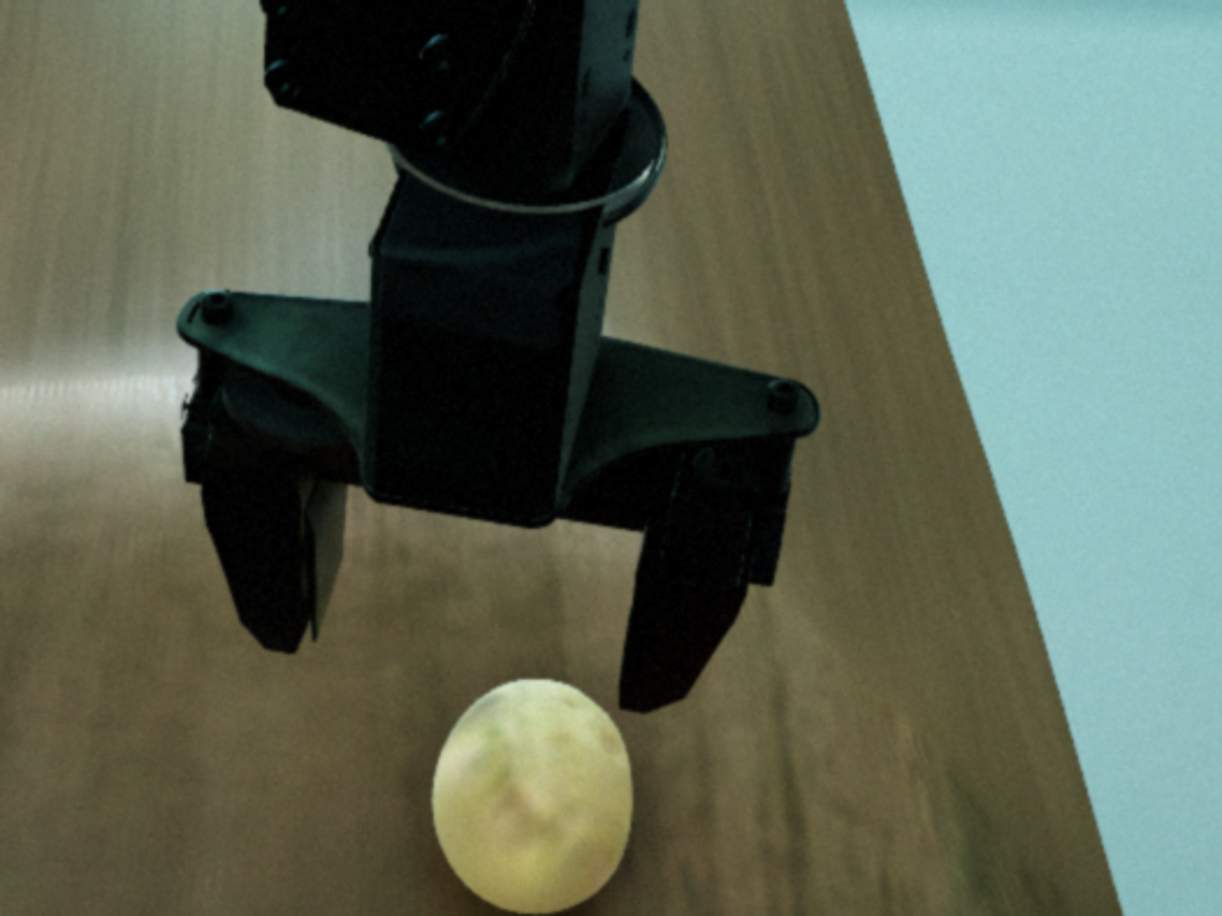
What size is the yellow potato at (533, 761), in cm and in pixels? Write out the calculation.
Actual size ≈ 4.6 cm
Edge pixels: (533, 680), (533, 913)
Size in the image = 913 - 680 = 233 px
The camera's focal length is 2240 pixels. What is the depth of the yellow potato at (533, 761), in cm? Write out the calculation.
Distance from the camera = focal length · actual size / size in the image = 2240 · 4.6 / 233 = 44.2 cm
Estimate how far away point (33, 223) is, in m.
0.555
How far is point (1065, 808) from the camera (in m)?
0.463
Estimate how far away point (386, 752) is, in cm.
45.3
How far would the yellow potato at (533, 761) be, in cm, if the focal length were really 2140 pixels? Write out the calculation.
Distance from the camera = focal length · actual size / size in the image = 2140 · 4.6 / 233 = 42.2 cm
